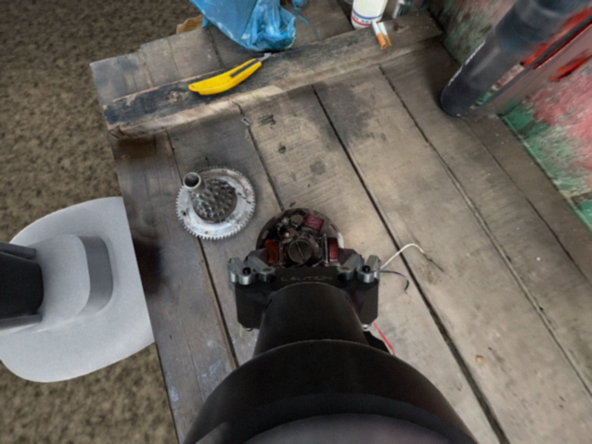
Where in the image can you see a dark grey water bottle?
(519,52)

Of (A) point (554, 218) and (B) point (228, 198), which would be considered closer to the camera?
(B) point (228, 198)

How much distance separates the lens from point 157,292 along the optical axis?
264 mm

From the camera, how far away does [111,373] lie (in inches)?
30.10

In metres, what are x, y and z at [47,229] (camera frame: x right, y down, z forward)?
(-0.821, 0.024, 0.600)

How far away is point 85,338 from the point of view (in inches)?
20.98

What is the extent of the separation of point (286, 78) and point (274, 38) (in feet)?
0.275

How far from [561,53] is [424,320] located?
1.353ft

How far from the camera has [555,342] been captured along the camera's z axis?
0.259m

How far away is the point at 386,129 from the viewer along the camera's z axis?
1.082 feet

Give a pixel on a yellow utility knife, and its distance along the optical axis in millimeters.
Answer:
(246, 69), 316 millimeters

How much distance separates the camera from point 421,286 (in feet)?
0.898

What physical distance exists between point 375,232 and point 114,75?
0.562m

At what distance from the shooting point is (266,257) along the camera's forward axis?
0.212 m

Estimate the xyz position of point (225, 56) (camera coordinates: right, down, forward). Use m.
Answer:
(-0.140, -0.327, 0.360)

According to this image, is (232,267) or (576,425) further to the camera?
(576,425)

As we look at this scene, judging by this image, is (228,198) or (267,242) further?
(228,198)

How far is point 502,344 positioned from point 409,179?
10.60 inches

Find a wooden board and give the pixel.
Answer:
[309,67]

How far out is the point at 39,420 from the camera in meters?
0.729
